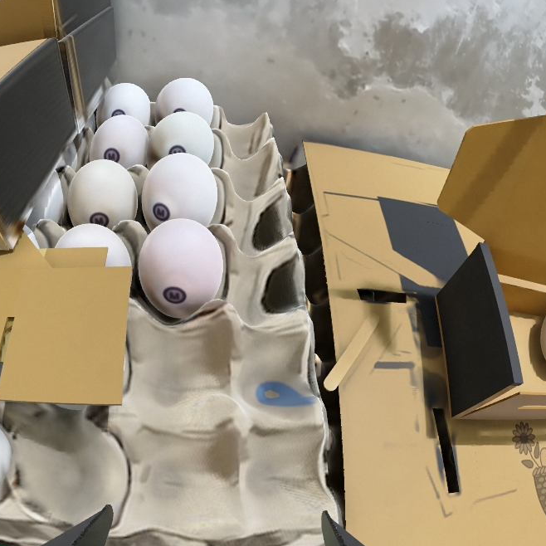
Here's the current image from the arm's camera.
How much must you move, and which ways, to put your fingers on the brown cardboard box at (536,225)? right by 0.188 m / up by 0.090 m / forward by 0.105 m
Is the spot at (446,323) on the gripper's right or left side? right
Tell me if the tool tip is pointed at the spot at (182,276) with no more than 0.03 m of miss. no
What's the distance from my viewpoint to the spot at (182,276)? 0.161 m
